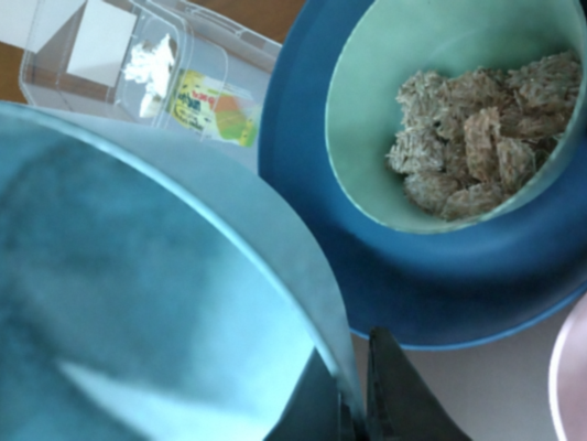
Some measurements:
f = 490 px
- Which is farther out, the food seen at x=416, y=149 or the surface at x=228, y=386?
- the food seen at x=416, y=149
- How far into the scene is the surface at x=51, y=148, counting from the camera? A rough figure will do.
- 0.11 m
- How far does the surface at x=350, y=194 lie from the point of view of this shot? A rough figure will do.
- 0.23 m
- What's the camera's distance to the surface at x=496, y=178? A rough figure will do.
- 0.20 m
